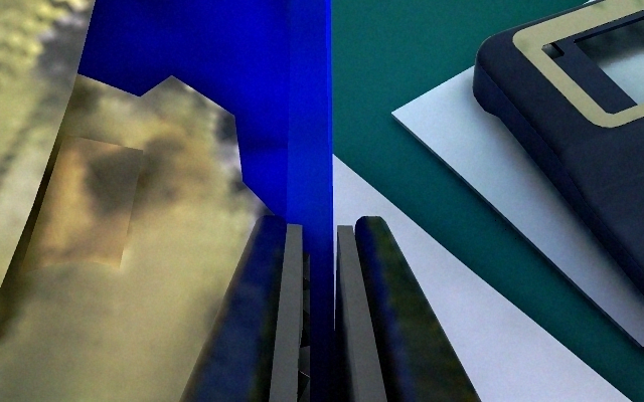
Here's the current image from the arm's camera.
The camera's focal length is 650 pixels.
distance from camera to the surface at x=188, y=102?
A: 13 cm B: 7 cm C: 4 cm
A
Find the distance between the surface at x=492, y=230 and the surface at x=69, y=270.
A: 30 cm B: 65 cm C: 143 cm D: 14 cm
D
How far is the surface at x=76, y=139 from me, looking through this camera?
A: 3 cm B: 10 cm C: 5 cm D: 21 cm
B
Is the surface at x=219, y=6 nearer to the point the photo was taken from than the surface at x=32, y=383?
A: Yes B: No
B
Identify whichever of the surface at x=96, y=218 and the surface at x=492, y=230 lies farther from the camera.
A: the surface at x=492, y=230 B: the surface at x=96, y=218
A
